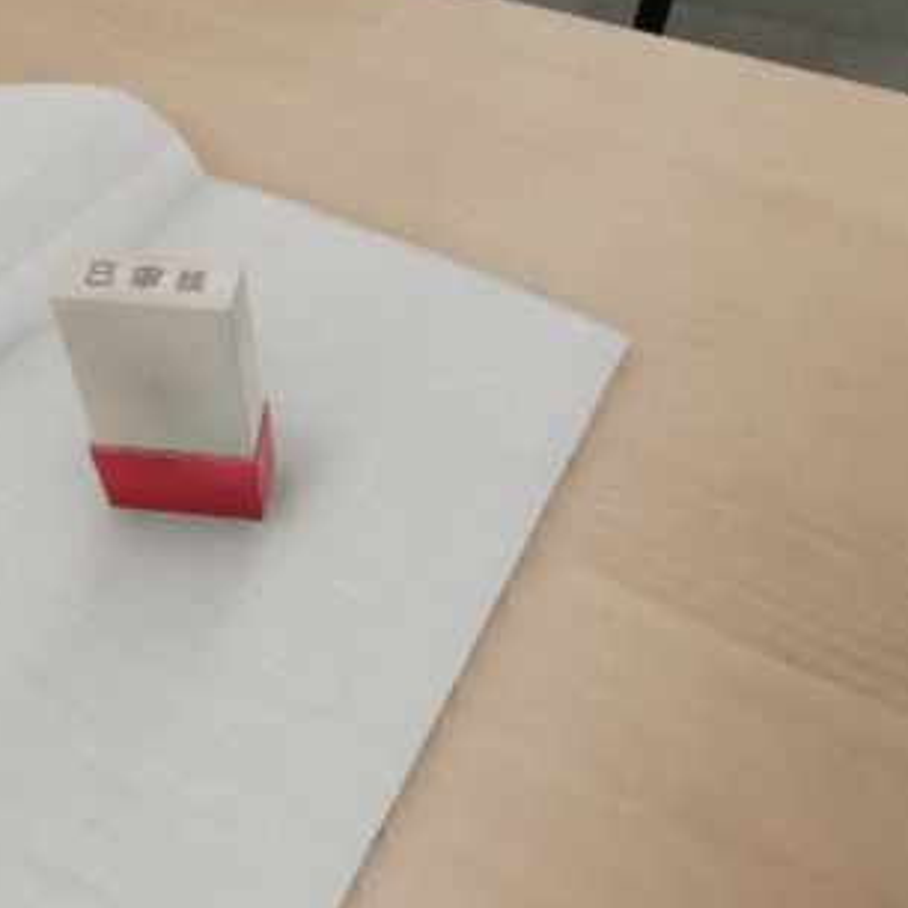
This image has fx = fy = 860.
Any idea how wide the rectangular stamp at (141,340) is? Reply in plain English. Just about 0.037 m.
